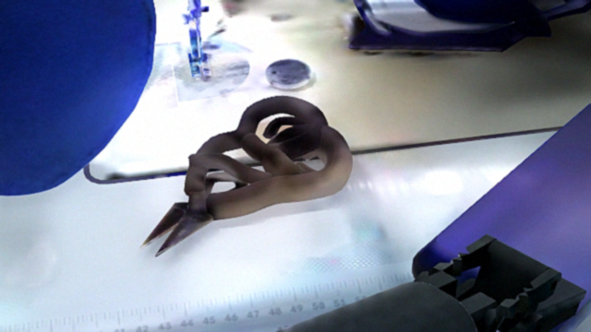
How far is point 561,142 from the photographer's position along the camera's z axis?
593mm

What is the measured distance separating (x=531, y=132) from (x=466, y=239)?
10.4 cm

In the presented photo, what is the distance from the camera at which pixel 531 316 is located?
1.474 ft

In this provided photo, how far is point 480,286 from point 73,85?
289mm

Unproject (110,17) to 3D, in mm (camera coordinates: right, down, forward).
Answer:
(-111, -90, 702)

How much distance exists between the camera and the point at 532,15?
690 mm

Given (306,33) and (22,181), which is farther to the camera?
(306,33)

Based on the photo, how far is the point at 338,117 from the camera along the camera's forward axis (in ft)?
2.072

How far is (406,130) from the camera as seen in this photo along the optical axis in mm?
622

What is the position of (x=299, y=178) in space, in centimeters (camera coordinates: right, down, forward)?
(0.2, 0.6, 57.0)

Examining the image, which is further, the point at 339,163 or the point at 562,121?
the point at 562,121

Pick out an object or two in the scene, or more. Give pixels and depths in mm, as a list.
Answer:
- brown scissors [186,217]: 562 mm
- small round disc [283,77]: 655 mm

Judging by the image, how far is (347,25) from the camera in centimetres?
70.2

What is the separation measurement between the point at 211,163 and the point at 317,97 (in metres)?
0.090

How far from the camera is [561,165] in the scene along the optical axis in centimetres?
58.0

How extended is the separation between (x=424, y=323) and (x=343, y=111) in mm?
270

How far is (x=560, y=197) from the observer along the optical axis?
0.563m
